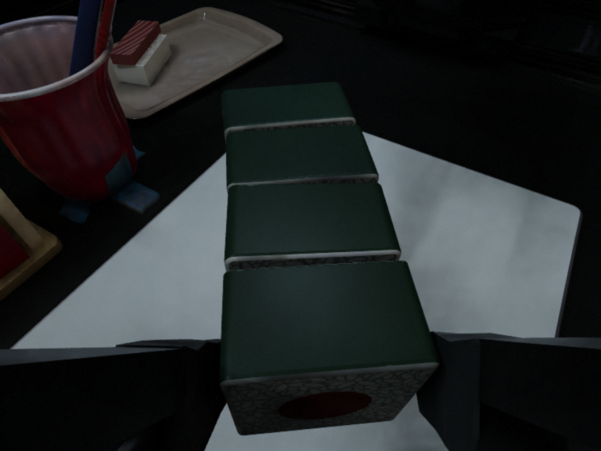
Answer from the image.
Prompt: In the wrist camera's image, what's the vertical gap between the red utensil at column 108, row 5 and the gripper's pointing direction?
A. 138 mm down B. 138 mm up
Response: B. 138 mm up

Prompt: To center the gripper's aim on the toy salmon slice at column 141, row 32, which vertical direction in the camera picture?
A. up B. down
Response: A. up

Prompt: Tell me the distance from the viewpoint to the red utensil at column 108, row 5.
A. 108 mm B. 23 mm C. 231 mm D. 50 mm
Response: C. 231 mm

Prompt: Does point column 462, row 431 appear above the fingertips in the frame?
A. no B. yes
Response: A. no

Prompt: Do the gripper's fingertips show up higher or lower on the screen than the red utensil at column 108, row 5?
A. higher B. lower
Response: B. lower

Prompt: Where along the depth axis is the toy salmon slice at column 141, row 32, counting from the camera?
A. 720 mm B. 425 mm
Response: B. 425 mm

